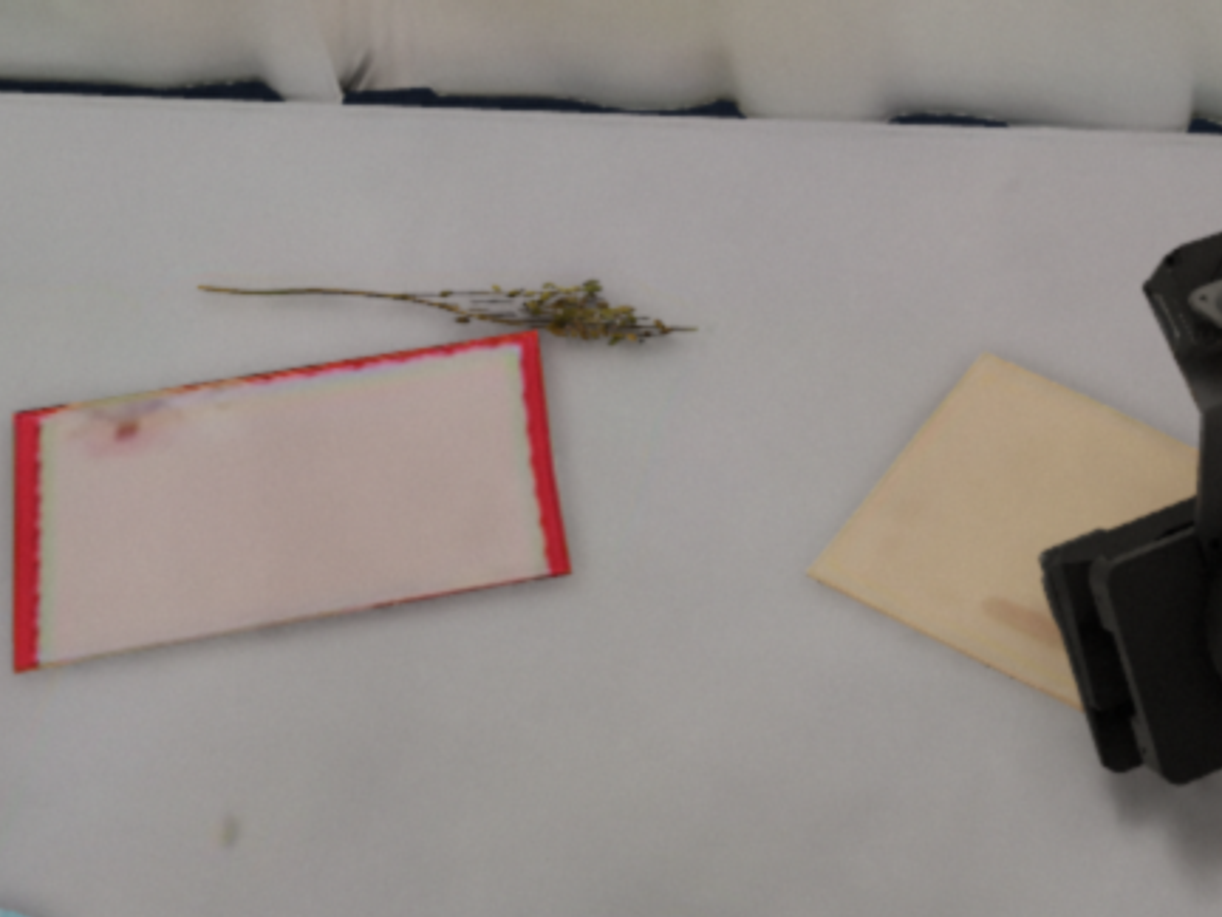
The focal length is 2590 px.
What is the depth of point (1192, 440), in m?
0.831
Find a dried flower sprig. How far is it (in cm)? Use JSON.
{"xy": [592, 287], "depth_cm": 86.3}
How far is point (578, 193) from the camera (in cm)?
90.7
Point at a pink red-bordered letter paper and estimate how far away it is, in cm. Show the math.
Location: (298, 488)
Endpoints: (11, 543), (554, 457)
Apparent size = sqrt((554 - 11)^2 + (543 - 457)^2) = 550 px
True size ≈ 17.1 cm
Distance = focal length * true size / apparent size = 2590 * 17.1 / 550 = 80.5 cm
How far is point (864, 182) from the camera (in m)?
0.907
